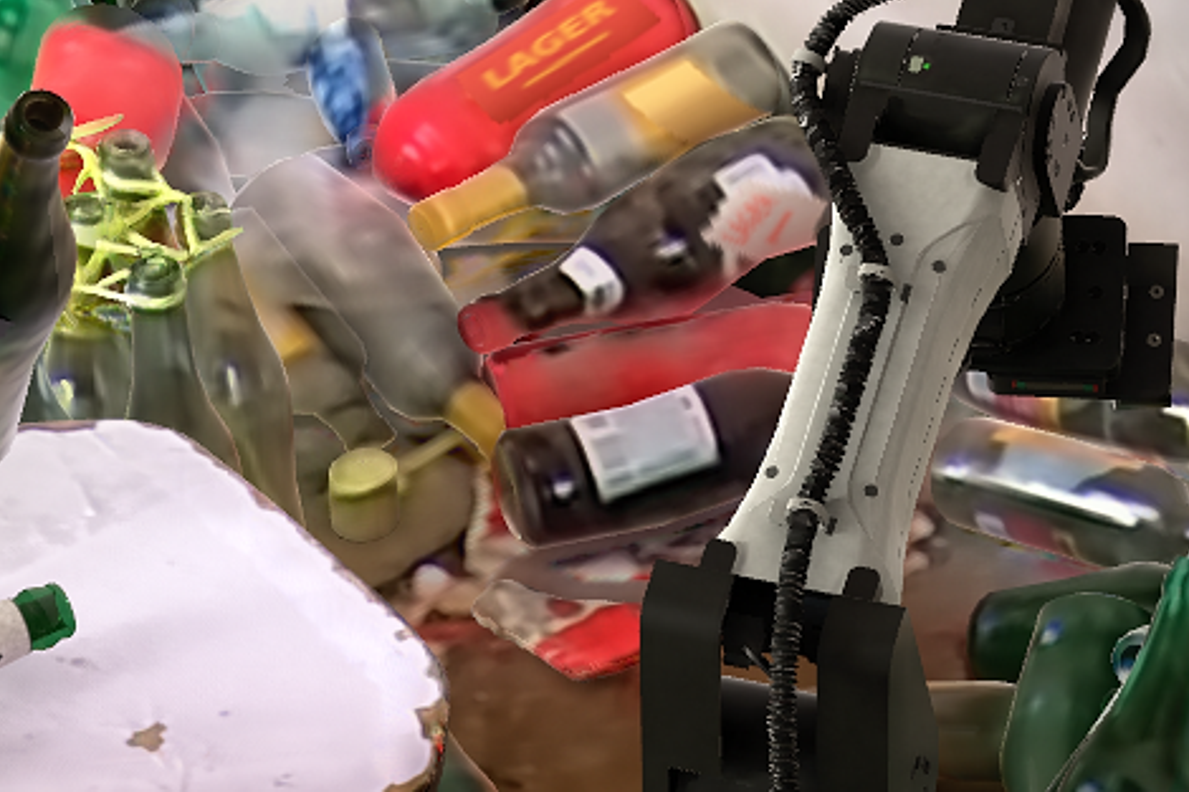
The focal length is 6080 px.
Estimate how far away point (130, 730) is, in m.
2.757
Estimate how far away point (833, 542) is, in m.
2.091
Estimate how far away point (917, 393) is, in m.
2.123
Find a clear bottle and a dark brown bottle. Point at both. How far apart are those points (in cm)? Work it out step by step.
Clear bottle: at (572, 142), depth ≈ 330.8 cm
Dark brown bottle: at (681, 464), depth ≈ 321.3 cm
Offset across the image ≈ 18.2 cm
Depth offset = 330.8 − 321.3 = 9.5 cm
Total distance = √(offset across the image² + depth offset²) = √(18.2² + 9.5²) = 20.5 cm
